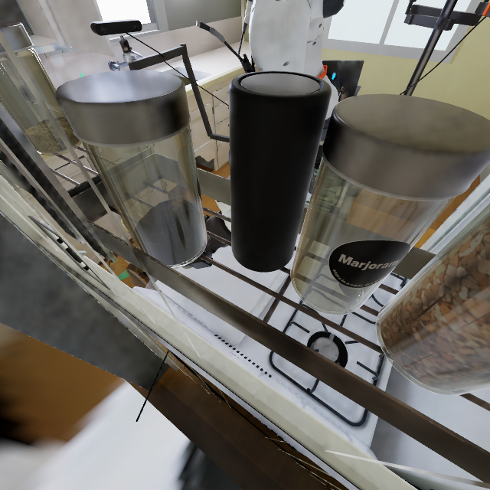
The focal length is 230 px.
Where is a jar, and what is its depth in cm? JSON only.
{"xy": [129, 161], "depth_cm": 8.4}
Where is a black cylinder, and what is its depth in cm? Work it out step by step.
Position in the image: (266, 206)
Endpoints: (280, 71), (280, 268)
Span in the image = 268 - 71 = 197 px
True span: about 9.2 cm
Depth = focal length * true span / span in the image = 230 * 9.2 / 197 = 10.7 cm
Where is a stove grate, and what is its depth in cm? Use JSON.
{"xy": [331, 409], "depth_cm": 48.7}
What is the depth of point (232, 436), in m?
1.156
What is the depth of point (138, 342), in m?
0.971
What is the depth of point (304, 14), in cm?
38.9
